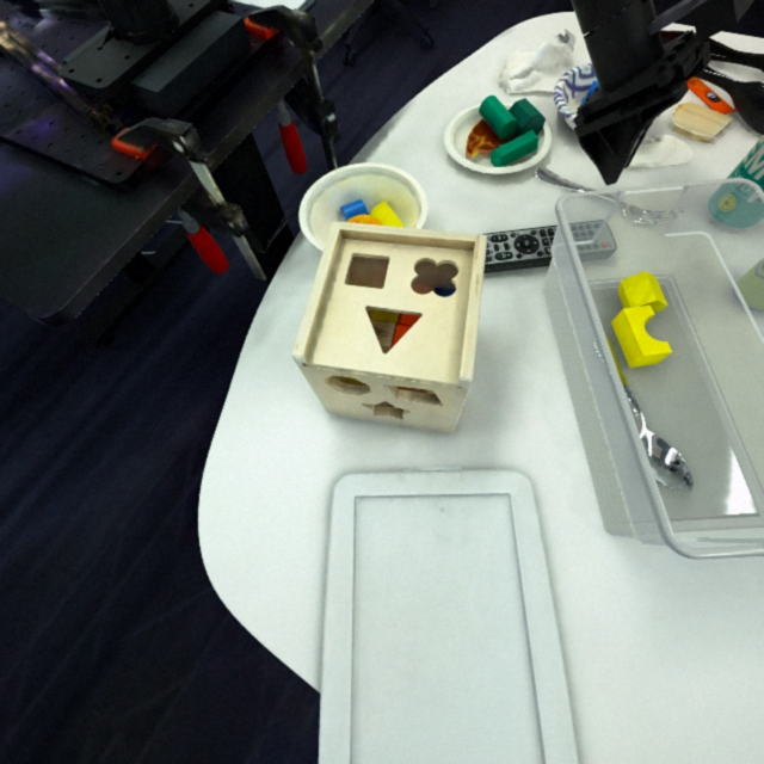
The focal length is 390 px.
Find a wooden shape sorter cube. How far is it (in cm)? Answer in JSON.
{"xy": [436, 350], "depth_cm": 31.4}
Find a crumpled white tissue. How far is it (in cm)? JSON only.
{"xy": [537, 67], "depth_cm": 62.3}
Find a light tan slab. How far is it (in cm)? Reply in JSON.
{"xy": [685, 125], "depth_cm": 56.0}
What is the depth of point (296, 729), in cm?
93.1
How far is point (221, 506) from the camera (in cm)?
40.6
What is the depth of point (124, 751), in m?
0.938
